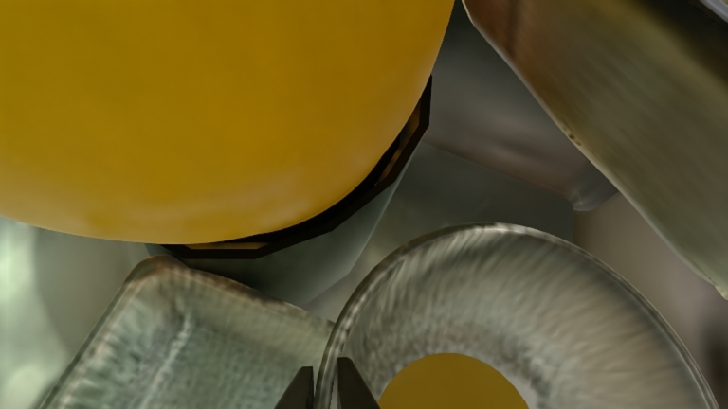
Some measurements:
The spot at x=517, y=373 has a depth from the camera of 6.4 inches.
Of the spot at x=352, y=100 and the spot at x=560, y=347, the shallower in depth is the spot at x=352, y=100.
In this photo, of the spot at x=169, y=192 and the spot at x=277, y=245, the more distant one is the spot at x=277, y=245.
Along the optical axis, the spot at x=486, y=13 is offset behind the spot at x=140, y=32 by 4.2 inches.
